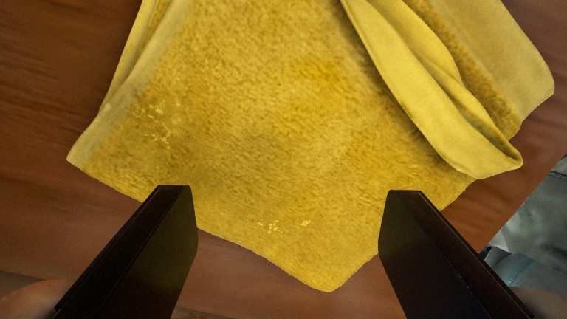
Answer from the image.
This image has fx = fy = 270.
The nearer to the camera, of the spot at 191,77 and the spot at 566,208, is the spot at 191,77.
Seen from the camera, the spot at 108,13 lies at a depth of 12.9 cm.
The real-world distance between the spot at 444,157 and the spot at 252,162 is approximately 8.9 cm.
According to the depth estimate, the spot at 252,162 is 13.2 cm from the camera.
